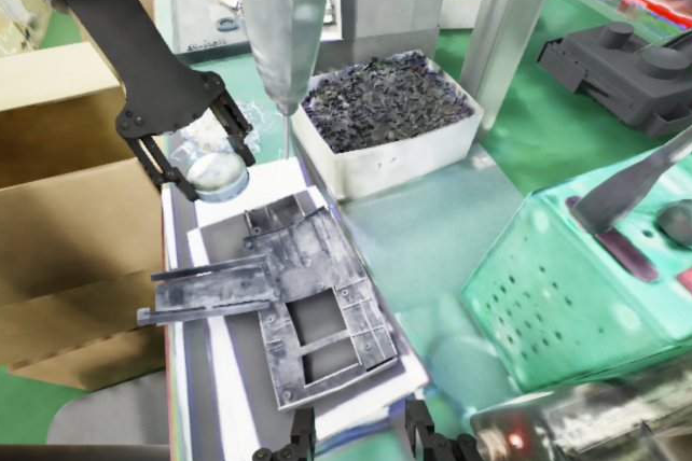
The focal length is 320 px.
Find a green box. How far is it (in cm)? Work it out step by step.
Position in the image: (674, 213)
Edge pixels: (578, 175), (652, 354)
Size in the image = √((652 − 578)² + (354 − 175)²) = 194 px
Actual size ≈ 10.0 cm
Distance from the camera = focal length × actual size / size in the image = 320 × 10.0 / 194 = 16.5 cm
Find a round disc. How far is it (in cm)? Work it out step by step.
Position in the image: (217, 168)
Edge pixels: (195, 190), (244, 162)
Size in the image = √((244 − 195)² + (190 − 162)²) = 56 px
Actual size ≈ 4.9 cm
Distance from the camera = focal length × actual size / size in the image = 320 × 4.9 / 56 = 28.0 cm
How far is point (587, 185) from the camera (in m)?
0.19
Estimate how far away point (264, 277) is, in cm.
28.1
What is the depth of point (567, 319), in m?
0.19
